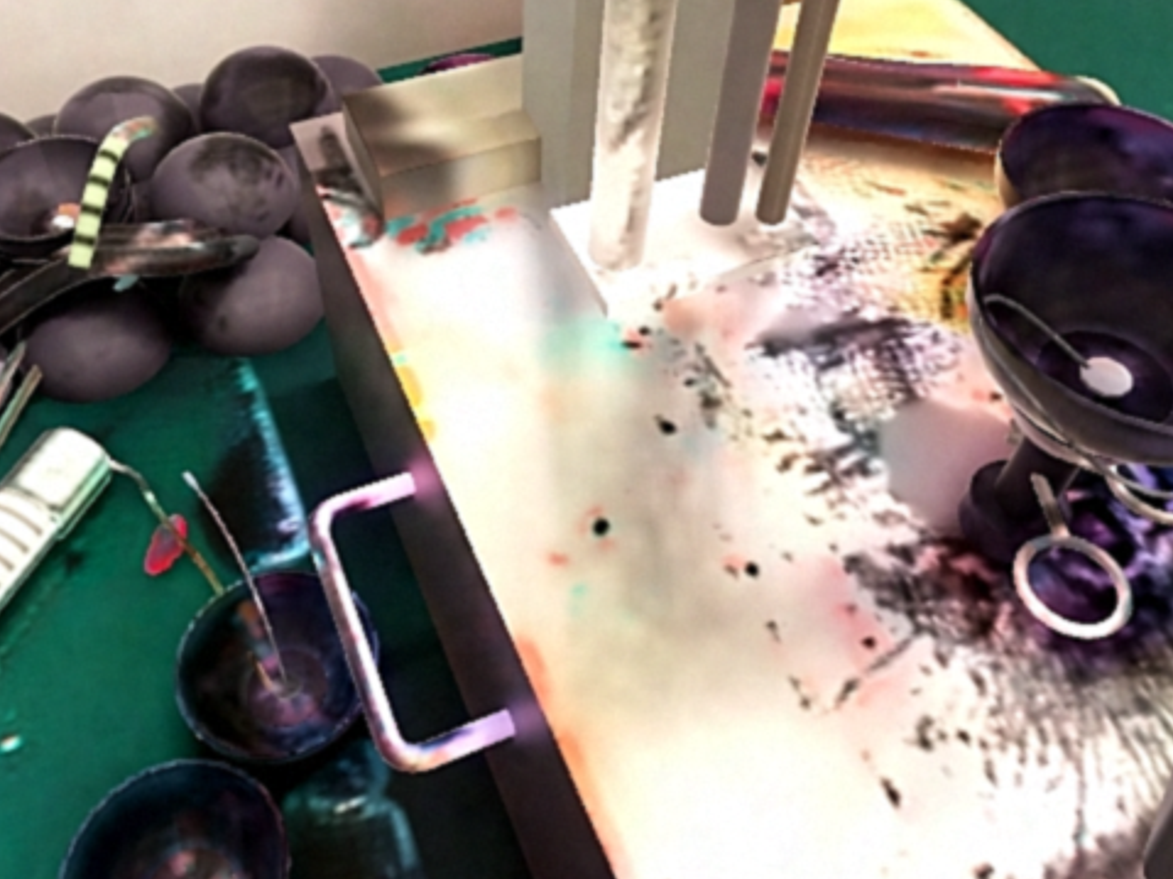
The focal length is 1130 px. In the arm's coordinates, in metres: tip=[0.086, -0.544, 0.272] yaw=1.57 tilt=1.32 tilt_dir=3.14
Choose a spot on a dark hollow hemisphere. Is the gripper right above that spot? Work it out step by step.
Dark hollow hemisphere: at (319, 669)
Spot straight below the gripper: below the picture
Offset right in the picture ~ -0.082 m
Offset up in the picture ~ 0.136 m
Picture right, in the arm's axes = (cos(yaw), sin(yaw)) = (cos(1.57), sin(1.57)) = (0.001, 1.000)
Picture up, in the arm's axes = (-sin(yaw), cos(yaw)) = (-1.000, 0.001)
Move = offset right * picture right + offset up * picture up = -0.082 * (0.001, 1.000) + 0.136 * (-1.000, 0.001) = (-0.136, -0.082) m
Goal = tip + move = (0.086, -0.544) + (-0.136, -0.082) = (-0.050, -0.626) m
Length of the move = sqrt((-0.136)**2 + (-0.082)**2) = 0.159 m
Lined up (within 0.02 m)? 0.159 >= 0.02, so no
